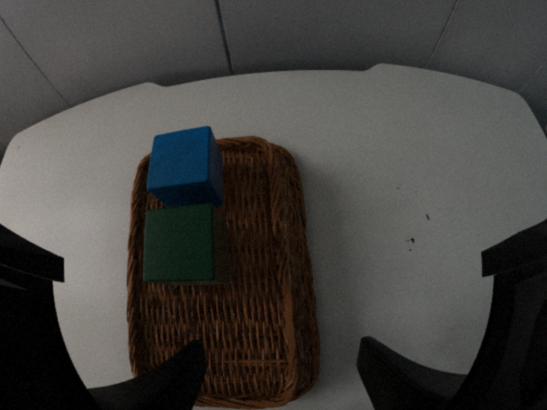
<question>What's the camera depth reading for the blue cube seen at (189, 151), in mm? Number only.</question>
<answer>168</answer>
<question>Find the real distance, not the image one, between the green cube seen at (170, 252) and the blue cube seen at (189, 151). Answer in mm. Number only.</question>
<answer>73</answer>
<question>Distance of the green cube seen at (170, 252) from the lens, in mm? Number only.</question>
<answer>141</answer>
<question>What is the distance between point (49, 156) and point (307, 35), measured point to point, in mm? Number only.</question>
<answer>533</answer>
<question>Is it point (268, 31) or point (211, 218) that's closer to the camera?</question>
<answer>point (211, 218)</answer>
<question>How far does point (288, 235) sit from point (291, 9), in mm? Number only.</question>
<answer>344</answer>
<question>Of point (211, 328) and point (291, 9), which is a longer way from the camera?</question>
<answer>point (291, 9)</answer>
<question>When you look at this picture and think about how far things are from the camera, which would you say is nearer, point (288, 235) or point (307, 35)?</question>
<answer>point (288, 235)</answer>
